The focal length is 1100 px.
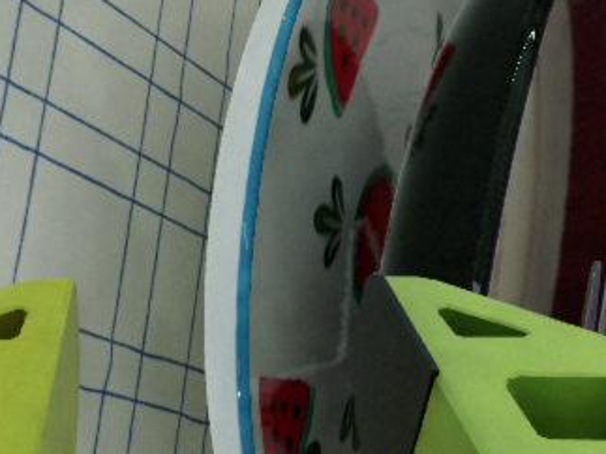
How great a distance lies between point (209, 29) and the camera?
0.306 m

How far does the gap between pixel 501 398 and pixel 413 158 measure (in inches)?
5.64

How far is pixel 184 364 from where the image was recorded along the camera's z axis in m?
0.289

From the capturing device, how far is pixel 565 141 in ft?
1.195

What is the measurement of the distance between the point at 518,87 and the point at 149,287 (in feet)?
0.368

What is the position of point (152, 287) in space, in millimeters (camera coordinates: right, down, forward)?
(-38, 16, 279)

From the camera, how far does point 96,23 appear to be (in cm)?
26.4

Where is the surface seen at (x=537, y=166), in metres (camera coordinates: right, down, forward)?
(0.072, -0.019, 0.360)

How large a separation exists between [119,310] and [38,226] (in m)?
0.035

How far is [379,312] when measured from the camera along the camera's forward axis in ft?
0.331

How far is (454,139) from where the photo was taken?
213mm

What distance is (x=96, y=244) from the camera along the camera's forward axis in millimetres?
260

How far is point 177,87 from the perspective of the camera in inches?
11.48

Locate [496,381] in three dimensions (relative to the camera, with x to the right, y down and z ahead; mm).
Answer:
(14, 11, 84)

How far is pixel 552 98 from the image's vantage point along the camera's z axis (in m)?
0.351
